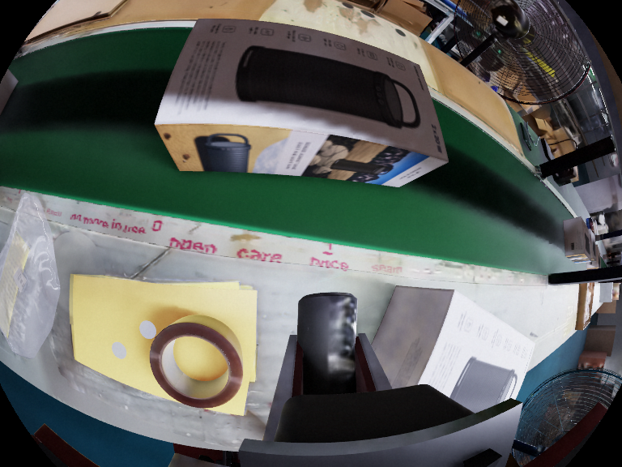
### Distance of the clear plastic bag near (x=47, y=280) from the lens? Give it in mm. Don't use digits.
one hundred eighty-nine millimetres

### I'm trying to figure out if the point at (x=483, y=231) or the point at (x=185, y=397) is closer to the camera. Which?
the point at (x=185, y=397)

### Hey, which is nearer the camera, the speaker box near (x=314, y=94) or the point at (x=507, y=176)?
the speaker box near (x=314, y=94)

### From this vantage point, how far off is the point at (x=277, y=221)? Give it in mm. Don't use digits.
three hundred twenty-eight millimetres

